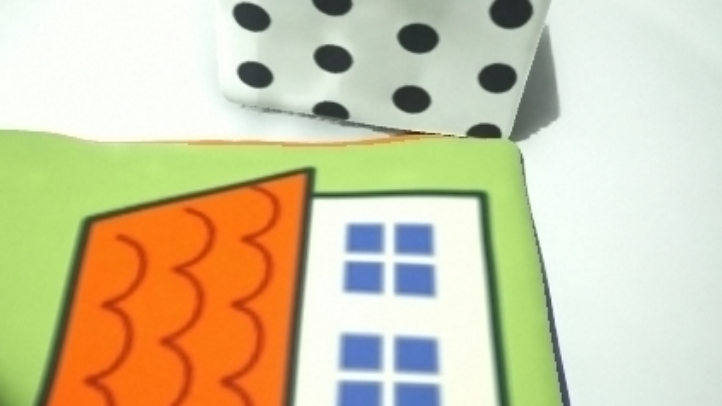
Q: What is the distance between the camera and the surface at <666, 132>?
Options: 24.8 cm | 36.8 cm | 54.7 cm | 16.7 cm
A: 24.8 cm
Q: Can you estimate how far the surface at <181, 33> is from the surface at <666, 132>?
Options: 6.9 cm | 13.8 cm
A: 13.8 cm
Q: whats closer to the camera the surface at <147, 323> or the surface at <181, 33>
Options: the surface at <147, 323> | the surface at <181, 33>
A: the surface at <147, 323>
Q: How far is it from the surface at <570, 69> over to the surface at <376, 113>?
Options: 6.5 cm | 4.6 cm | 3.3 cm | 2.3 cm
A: 6.5 cm
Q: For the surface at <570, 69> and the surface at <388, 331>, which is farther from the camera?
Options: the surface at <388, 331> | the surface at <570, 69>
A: the surface at <570, 69>
